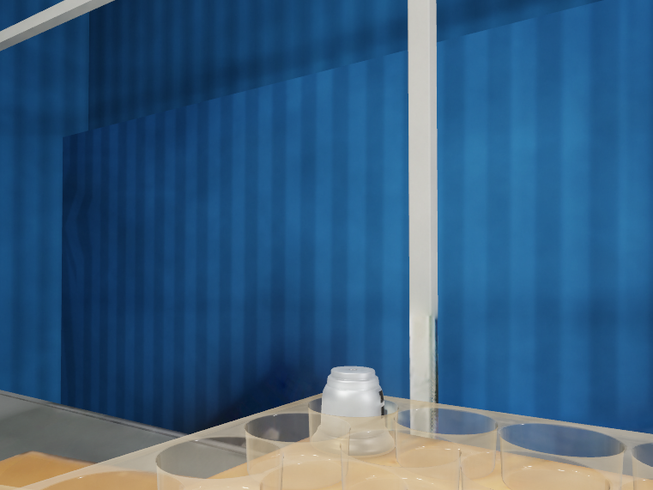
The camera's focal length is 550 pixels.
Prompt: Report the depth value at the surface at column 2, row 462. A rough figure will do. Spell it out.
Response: four feet

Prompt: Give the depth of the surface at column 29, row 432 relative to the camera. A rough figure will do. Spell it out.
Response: five feet

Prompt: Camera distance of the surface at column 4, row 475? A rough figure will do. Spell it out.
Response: three feet

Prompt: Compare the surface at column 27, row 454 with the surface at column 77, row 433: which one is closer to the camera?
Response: the surface at column 27, row 454

